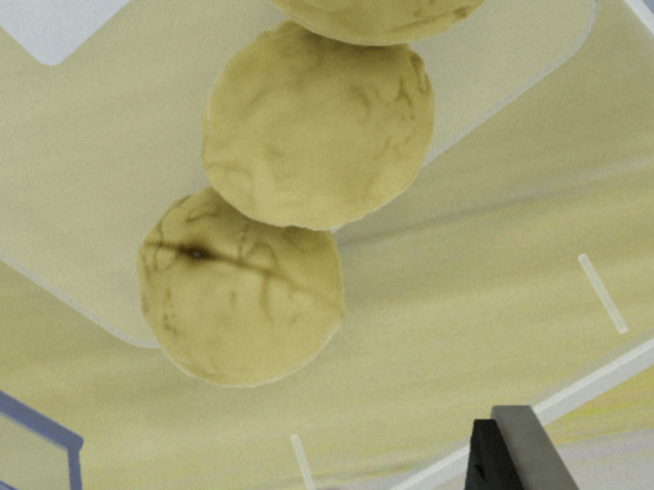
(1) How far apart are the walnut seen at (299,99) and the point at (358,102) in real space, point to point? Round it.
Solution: 0.01 m
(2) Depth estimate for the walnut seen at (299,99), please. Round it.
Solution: 0.18 m
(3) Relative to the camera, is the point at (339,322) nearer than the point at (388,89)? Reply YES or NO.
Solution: NO
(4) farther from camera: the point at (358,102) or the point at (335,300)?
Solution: the point at (335,300)
